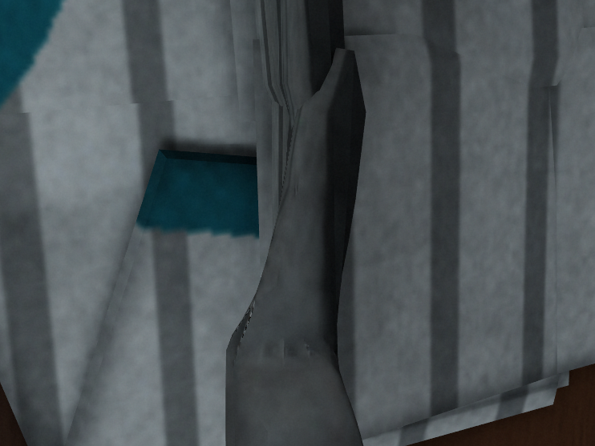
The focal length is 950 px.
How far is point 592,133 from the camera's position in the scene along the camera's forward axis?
0.203 metres

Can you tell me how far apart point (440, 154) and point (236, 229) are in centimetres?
4.1

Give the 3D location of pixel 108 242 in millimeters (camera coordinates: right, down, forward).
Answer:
(-34, 3, 173)

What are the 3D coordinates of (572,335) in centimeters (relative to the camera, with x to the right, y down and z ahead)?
(6.1, 2.5, 21.3)

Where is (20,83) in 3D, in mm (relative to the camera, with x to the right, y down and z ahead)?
(-47, -24, 161)

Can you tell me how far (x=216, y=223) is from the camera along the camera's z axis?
0.578ft

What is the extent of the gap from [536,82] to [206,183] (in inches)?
2.81

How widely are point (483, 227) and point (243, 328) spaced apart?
0.107 metres

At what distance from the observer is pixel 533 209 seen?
0.200m

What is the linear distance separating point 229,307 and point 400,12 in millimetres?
64

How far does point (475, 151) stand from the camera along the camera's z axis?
0.188 metres

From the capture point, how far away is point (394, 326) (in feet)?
0.598

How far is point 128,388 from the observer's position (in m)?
0.177

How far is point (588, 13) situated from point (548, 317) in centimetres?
6.5

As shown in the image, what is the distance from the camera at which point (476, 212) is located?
19.0 centimetres

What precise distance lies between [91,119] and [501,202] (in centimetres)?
8.4

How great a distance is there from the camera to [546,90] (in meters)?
0.197

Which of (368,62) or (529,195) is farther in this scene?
(529,195)

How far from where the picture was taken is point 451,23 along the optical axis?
0.180 m

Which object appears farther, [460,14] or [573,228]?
[573,228]
